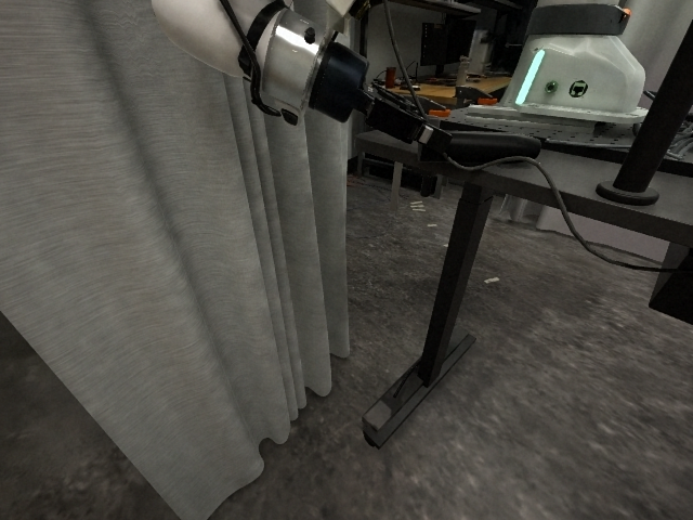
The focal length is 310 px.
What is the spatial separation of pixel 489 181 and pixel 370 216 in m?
2.00

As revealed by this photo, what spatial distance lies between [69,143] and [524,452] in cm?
137.0

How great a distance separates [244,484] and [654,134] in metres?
1.14

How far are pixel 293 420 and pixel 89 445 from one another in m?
0.66

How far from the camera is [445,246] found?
6.723ft

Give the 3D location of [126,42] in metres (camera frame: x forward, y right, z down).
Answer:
(0.420, -0.300, -0.296)

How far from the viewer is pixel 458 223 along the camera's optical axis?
0.75 meters

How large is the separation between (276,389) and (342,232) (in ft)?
1.59

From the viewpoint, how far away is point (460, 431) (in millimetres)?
1069

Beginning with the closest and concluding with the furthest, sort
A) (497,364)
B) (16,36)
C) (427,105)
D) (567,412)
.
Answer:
(16,36), (427,105), (567,412), (497,364)

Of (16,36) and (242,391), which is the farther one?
(242,391)

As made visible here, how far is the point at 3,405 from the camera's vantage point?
109.8 cm

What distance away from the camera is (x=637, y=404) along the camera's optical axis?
1.17 m

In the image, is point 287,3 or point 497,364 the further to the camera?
point 497,364

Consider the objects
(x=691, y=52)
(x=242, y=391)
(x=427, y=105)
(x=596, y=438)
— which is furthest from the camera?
(x=596, y=438)

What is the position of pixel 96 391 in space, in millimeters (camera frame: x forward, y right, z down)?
(504, -408, 215)

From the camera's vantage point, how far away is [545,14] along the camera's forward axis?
1.553ft

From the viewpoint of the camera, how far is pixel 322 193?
0.89 m

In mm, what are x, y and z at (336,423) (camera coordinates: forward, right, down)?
(1081, -36, 571)

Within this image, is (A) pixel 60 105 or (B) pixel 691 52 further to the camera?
(A) pixel 60 105

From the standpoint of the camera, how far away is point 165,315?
536 millimetres

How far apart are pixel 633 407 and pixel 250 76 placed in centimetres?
162.7

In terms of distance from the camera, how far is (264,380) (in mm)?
816
